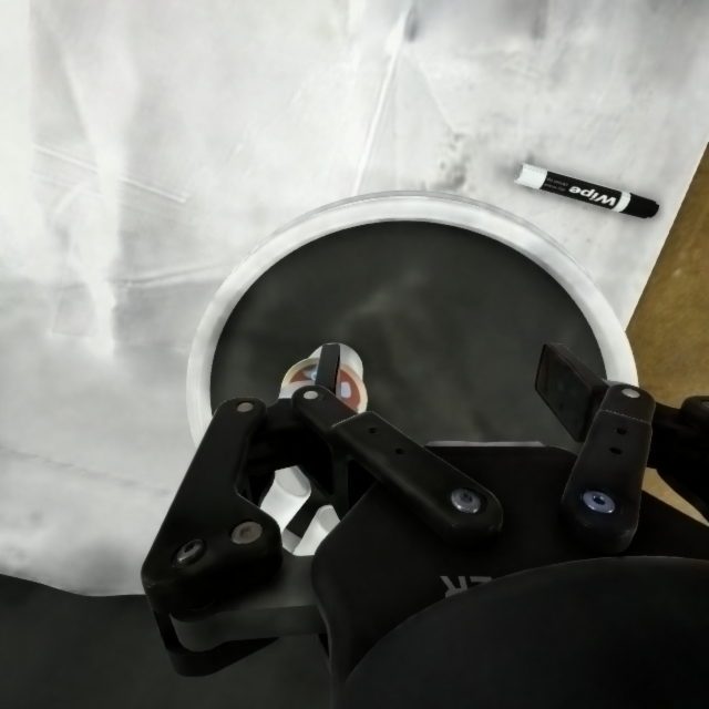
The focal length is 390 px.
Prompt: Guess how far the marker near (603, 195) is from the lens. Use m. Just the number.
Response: 0.347

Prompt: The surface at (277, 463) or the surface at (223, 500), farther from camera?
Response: surface at (277, 463)

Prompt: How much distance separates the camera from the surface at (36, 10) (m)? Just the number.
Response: 0.361

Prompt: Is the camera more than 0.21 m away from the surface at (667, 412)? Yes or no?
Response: No.

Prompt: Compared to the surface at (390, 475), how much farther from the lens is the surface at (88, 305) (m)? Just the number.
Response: 0.383

